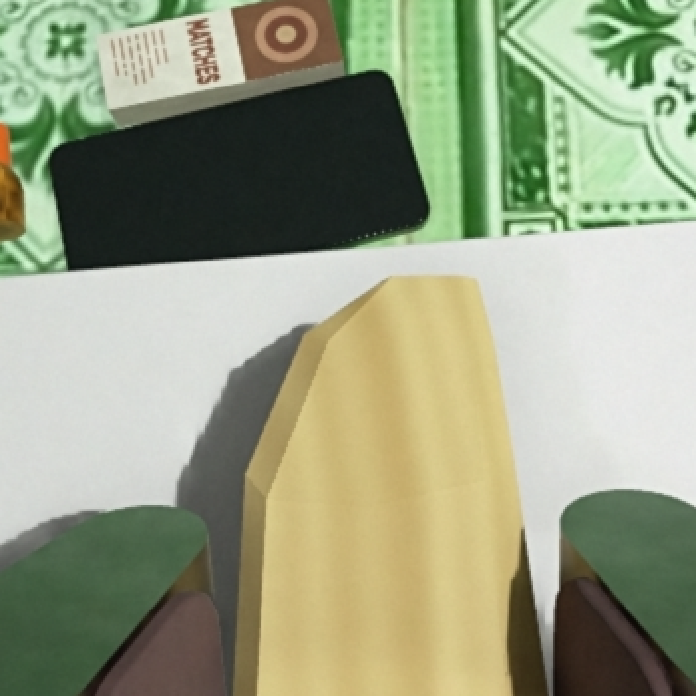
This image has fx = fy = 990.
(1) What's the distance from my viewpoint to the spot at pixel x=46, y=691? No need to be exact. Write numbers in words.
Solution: eleven centimetres
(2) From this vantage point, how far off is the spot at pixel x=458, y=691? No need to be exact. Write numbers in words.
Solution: fourteen centimetres
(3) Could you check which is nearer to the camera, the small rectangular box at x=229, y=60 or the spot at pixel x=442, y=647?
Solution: the spot at pixel x=442, y=647
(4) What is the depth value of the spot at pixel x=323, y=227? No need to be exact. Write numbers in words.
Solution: fifty-eight centimetres
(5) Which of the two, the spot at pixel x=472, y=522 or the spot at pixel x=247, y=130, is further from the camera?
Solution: the spot at pixel x=247, y=130
